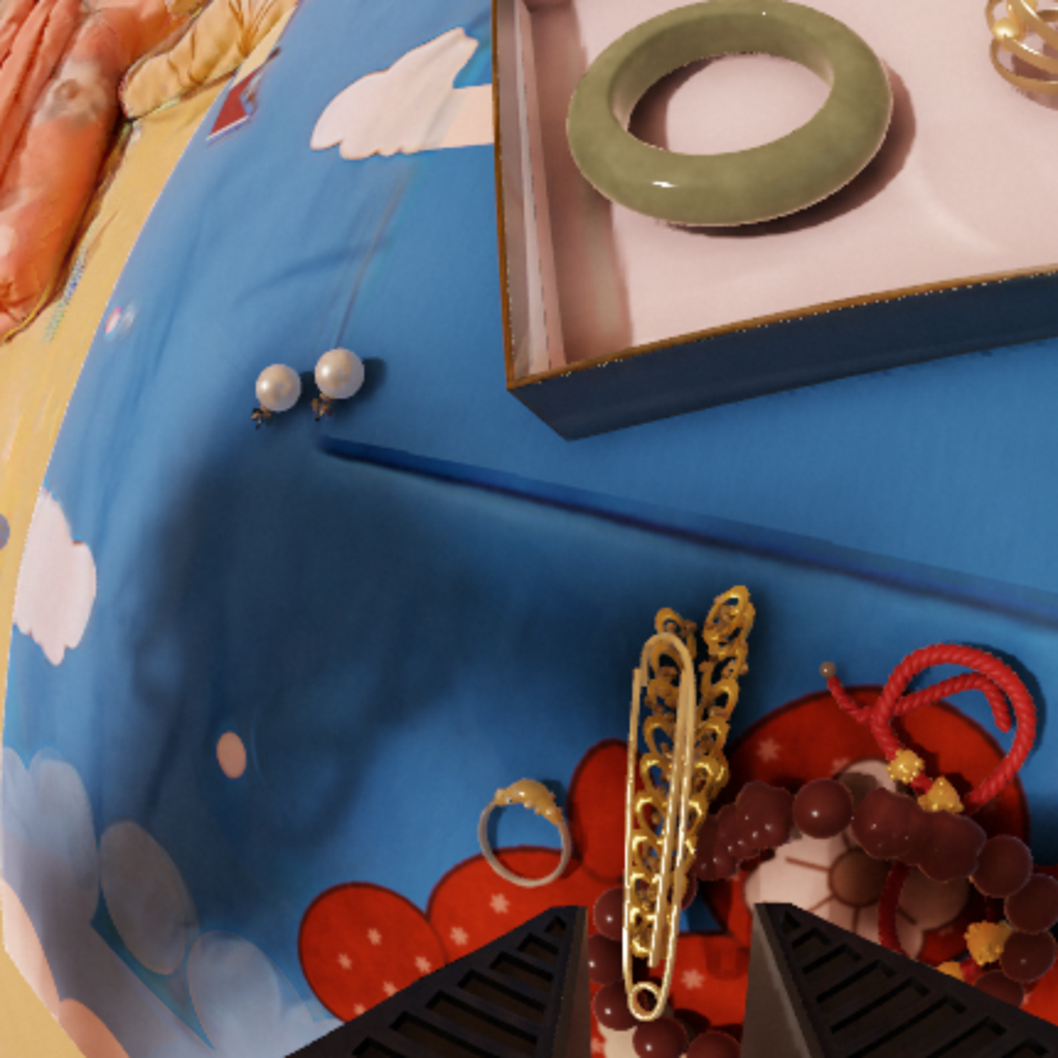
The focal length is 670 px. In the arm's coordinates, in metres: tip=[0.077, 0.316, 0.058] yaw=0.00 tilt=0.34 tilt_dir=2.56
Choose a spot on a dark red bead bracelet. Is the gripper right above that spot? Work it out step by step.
Dark red bead bracelet: pixel (751, 818)
Where the gripper would land: (729, 880)
Gap right in the image ≈ 0.006 m
Gap up in the image ≈ 0.016 m
Image right, in the arm's axes = (cos(yaw), sin(yaw)) = (cos(0.00), sin(0.00)) = (1.000, 0.000)
Image up, in the arm's axes = (-sin(yaw), cos(yaw)) = (0.000, 1.000)
Move = gap right · image right + gap up · image up = 0.006 · (1.000, 0.000) + 0.016 · (0.000, 1.000) = (0.006, 0.016) m
New position = tip + move = (0.077, 0.316) + (0.006, 0.016) = (0.083, 0.332) m
Distance to move = √(0.006² + 0.016²) = 0.017 m
Lined up (within 0.02 m)? 0.017 < 0.02, so yes
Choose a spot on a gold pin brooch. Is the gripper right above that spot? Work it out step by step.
Gold pin brooch: pixel (663, 941)
Where the gripper would land: (729, 880)
Gap right in the image ≈ -0.010 m
Gap up in the image ≈ -0.008 m
Image right, in the arm's axes = (cos(yaw), sin(yaw)) = (cos(0.00), sin(0.00)) = (1.000, 0.000)
Image up, in the arm's axes = (-sin(yaw), cos(yaw)) = (0.000, 1.000)
Move = gap right · image right + gap up · image up = -0.010 · (1.000, 0.000) + (-0.008) · (0.000, 1.000) = (-0.010, -0.008) m
New position = tip + move = (0.077, 0.316) + (-0.010, -0.008) = (0.067, 0.308) m
Distance to move = √((-0.010)² + (-0.008)²) = 0.013 m
Lined up (within 0.02 m)? 0.013 < 0.02, so yes
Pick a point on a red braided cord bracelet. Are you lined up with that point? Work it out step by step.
Red braided cord bracelet: pixel (948, 798)
Where the gripper would land: (729, 880)
Gap right in the image ≈ 0.041 m
Gap up in the image ≈ 0.017 m
Image right, in the arm's axes = (cos(yaw), sin(yaw)) = (cos(0.00), sin(0.00)) = (1.000, 0.000)
Image up, in the arm's axes = (-sin(yaw), cos(yaw)) = (0.000, 1.000)
Move = gap right · image right + gap up · image up = 0.041 · (1.000, 0.000) + 0.017 · (0.000, 1.000) = (0.041, 0.017) m
New position = tip + move = (0.077, 0.316) + (0.041, 0.017) = (0.118, 0.333) m
Distance to move = √(0.041² + 0.017²) = 0.044 m
Lined up (within 0.02 m)? 0.044 ≥ 0.02, so no
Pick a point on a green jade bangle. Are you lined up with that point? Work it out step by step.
Green jade bangle: pixel (631, 168)
Where the gripper would land: (729, 880)
Gap right in the image ≈ -0.014 m
Gap up in the image ≈ 0.151 m
Image right, in the arm's axes = (cos(yaw), sin(yaw)) = (cos(0.00), sin(0.00)) = (1.000, 0.000)
Image up, in the arm's axes = (-sin(yaw), cos(yaw)) = (0.000, 1.000)
Move = gap right · image right + gap up · image up = -0.014 · (1.000, 0.000) + 0.151 · (0.000, 1.000) = (-0.014, 0.151) m
New position = tip + move = (0.077, 0.316) + (-0.014, 0.151) = (0.063, 0.467) m
Distance to move = √((-0.014)² + 0.151²) = 0.152 m
Lined up (within 0.02 m)? 0.152 ≥ 0.02, so no
